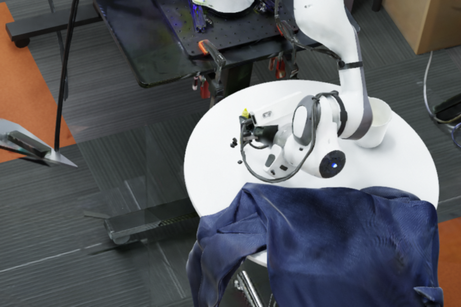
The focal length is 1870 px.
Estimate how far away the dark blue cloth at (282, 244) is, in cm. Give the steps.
Real span ≈ 56.4 cm
Edges: (194, 244), (439, 244)
Span in pixels = 439 − 194 = 245 px
Distance from the camera = focal length × real span / span in pixels = 1870 × 56.4 / 245 = 430.5 cm
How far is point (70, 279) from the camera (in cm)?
502.7
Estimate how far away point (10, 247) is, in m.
5.076
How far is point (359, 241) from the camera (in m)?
4.236
